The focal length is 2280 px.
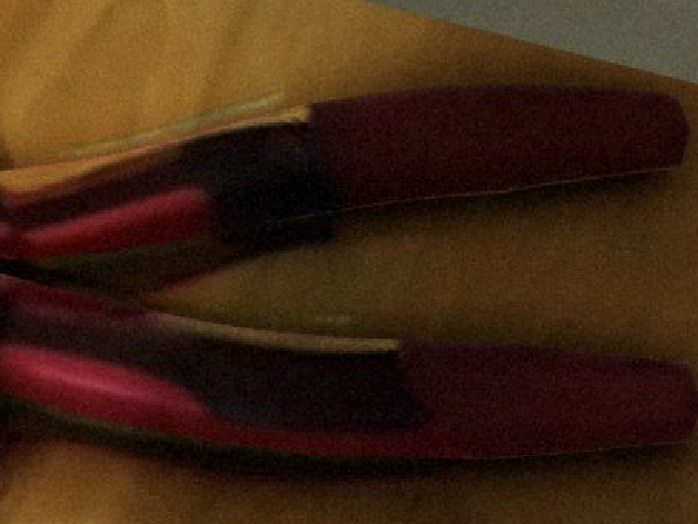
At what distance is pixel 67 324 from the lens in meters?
0.324

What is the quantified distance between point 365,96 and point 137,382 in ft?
0.189

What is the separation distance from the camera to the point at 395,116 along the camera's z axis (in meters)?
0.341

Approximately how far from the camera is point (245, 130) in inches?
13.44

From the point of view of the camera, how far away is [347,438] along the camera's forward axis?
1.059 ft

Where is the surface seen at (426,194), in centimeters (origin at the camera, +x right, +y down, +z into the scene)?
(1.2, -1.0, 34.4)

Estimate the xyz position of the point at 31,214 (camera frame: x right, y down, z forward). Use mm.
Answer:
(-47, -7, 335)

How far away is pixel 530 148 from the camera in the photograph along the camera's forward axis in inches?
13.43

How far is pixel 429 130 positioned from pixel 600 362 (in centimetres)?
4.4

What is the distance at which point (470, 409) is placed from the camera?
1.052ft

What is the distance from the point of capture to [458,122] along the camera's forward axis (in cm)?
34.1

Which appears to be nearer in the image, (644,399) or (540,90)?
(644,399)

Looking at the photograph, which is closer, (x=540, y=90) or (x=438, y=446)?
(x=438, y=446)

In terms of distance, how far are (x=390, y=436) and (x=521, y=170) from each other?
4.8 cm

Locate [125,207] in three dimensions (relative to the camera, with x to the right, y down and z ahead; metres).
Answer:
(-0.033, -0.008, 0.336)

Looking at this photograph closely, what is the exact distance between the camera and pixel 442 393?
32.1 cm

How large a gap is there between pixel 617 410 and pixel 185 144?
0.248 feet

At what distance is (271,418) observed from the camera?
321 mm
